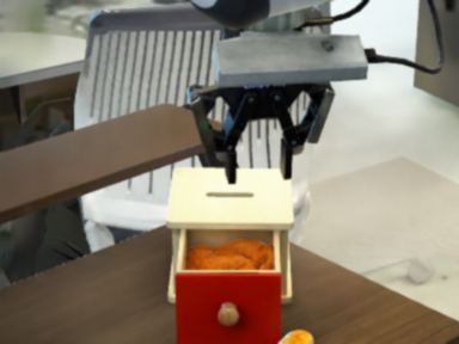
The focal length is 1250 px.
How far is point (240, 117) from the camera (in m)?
1.186
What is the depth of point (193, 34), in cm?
201.1
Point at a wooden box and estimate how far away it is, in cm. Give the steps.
Pixel: (233, 295)
Endpoints: (173, 255), (289, 255)
Apparent size = 289 − 173 = 116 px
True size ≈ 13.5 cm
Distance = focal length × true size / apparent size = 1250 × 13.5 / 116 = 145.5 cm
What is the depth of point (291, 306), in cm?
148.3
